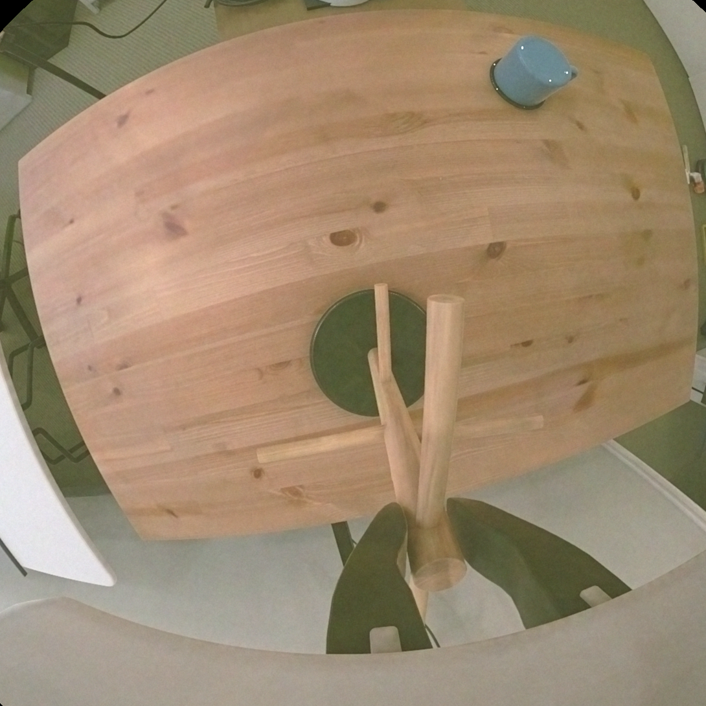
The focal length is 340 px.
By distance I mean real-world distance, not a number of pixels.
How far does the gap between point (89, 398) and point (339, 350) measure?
0.412 metres

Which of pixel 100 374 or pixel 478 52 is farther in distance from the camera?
pixel 100 374

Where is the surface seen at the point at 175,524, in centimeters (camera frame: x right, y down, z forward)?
(-31.6, 29.7, 49.0)

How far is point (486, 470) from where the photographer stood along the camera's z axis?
48.1 cm

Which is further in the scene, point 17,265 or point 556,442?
point 17,265

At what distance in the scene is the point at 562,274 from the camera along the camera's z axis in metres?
0.407

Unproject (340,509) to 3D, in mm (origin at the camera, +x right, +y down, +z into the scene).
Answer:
(-21, 241, 487)

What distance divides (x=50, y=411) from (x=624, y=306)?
212.0 cm

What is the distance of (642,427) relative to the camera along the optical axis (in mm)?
1352

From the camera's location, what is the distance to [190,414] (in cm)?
43.8

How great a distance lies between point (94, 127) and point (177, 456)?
52.1cm

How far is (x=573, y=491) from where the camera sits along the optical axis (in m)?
0.724

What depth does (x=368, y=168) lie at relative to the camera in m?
0.368

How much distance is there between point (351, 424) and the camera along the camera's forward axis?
450 mm

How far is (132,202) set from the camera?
14.21 inches

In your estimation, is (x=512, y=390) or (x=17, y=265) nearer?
(x=512, y=390)

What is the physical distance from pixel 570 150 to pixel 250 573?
3.623ft
